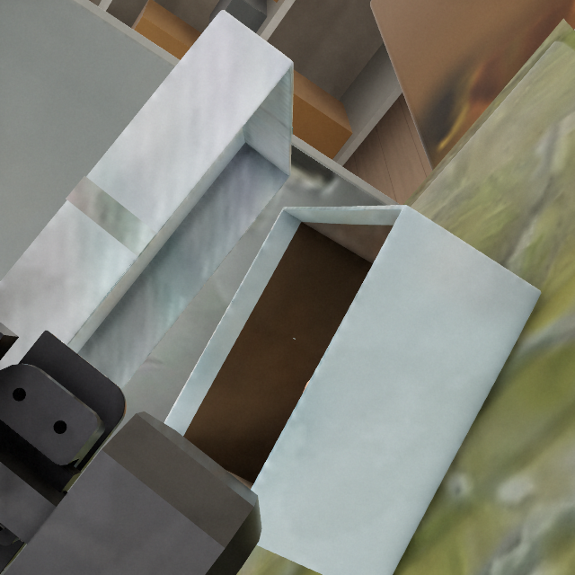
(1) which of point [353, 442] and point [455, 45] does the camera see from farther away
Solution: Point [455, 45].
(2) In terms of distance to the camera, which is greater: point [225, 316] or the light blue open box at [448, 312]?
Solution: Point [225, 316].
(3) how far away is point [55, 453] from the camera in this shot
[centimeters]
Solution: 19.7 cm.
(4) i need the depth for point [127, 534]
[centimeters]
Solution: 18.3 cm.
(5) Straight-line distance, the light blue open box at [448, 312] to point [573, 274]? [centimeters]
Solution: 5.4 cm.
(6) Does point [573, 274] or point [283, 199] sit farther from the camera?
Solution: Point [283, 199].
